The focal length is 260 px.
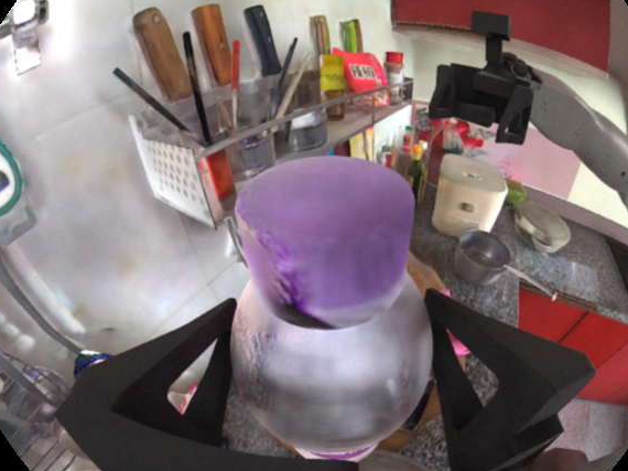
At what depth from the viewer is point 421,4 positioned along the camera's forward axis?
1.795ft

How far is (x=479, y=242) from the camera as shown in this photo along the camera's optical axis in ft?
2.370

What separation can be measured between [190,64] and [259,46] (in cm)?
18.9

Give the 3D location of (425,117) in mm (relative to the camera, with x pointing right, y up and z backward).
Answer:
(533, 561, -1079)

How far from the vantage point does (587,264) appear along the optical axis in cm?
62.3

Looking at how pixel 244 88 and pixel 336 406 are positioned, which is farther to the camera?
pixel 244 88

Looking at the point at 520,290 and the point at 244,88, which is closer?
the point at 244,88

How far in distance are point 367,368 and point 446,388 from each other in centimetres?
4.3

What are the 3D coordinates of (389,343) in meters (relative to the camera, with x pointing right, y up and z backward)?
(0.022, -0.031, -0.069)

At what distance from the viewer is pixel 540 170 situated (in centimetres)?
86.3

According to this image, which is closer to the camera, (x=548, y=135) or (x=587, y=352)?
(x=548, y=135)

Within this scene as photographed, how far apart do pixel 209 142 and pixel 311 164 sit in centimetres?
16.3

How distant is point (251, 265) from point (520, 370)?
71mm

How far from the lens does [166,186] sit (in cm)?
22.4

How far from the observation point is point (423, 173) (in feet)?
3.024

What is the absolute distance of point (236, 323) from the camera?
8.9cm

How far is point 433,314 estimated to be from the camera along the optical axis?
0.097 meters
